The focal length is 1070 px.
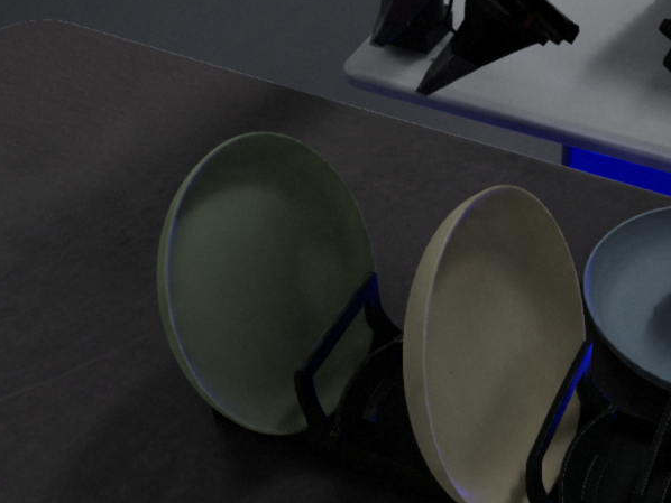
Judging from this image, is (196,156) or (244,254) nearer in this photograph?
(244,254)

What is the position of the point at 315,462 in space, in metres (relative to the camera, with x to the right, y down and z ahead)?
(-0.013, 0.138, 0.701)

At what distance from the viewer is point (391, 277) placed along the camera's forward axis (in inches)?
32.52

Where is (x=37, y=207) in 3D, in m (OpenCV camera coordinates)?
(-0.252, -0.037, 0.922)

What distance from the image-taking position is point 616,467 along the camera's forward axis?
0.67 m

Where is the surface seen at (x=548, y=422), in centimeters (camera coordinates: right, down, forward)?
(12.3, 9.9, 61.4)

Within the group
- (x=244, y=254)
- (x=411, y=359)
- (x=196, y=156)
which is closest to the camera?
(x=411, y=359)

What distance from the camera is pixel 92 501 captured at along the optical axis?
69.2 centimetres

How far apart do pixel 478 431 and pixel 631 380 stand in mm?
153

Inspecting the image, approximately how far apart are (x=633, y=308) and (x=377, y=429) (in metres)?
0.22

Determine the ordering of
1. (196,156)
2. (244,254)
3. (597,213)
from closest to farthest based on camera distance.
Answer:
1. (244,254)
2. (597,213)
3. (196,156)

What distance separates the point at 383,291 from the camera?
0.81 metres

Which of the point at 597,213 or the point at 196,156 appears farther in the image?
the point at 196,156

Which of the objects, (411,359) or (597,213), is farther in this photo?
(597,213)

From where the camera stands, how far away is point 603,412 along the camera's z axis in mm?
680

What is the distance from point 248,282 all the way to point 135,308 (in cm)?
15.8

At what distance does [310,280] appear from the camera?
2.438 feet

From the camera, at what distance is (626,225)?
81.1cm

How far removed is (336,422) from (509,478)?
4.60 inches

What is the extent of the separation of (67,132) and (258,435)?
414mm

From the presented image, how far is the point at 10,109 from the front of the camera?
1038mm

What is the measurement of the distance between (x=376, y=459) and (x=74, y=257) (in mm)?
333

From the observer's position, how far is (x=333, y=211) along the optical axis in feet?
2.48
